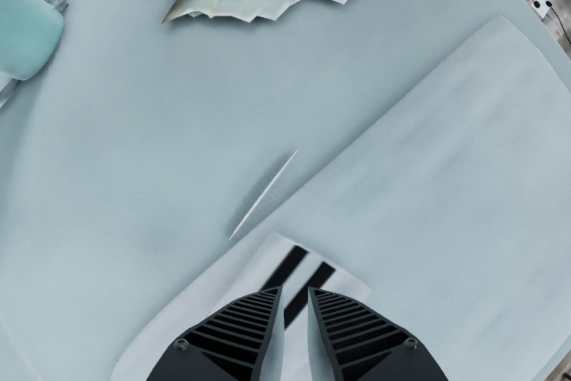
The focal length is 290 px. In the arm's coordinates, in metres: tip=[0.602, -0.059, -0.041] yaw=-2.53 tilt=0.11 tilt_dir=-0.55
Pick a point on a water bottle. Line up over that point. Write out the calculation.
Water bottle: at (18, 45)
Where the gripper would land: (298, 286)
Offset right in the picture ≈ -0.231 m
Offset up in the picture ≈ 0.181 m
Picture right, in the arm's axes = (cos(yaw), sin(yaw)) = (cos(-2.53), sin(-2.53)) = (-0.819, -0.574)
Picture up, in the arm's axes = (-sin(yaw), cos(yaw)) = (0.574, -0.819)
Move = offset right × picture right + offset up × picture up = -0.231 × (-0.819, -0.574) + 0.181 × (0.574, -0.819) = (0.293, -0.016) m
Target = tip + move = (0.602, -0.059) + (0.293, -0.016) = (0.895, -0.075) m
Distance to move = √(0.293² + (-0.016)²) = 0.293 m
Lined up to begin with (within 0.02 m)? 0.293 ≥ 0.02, so no
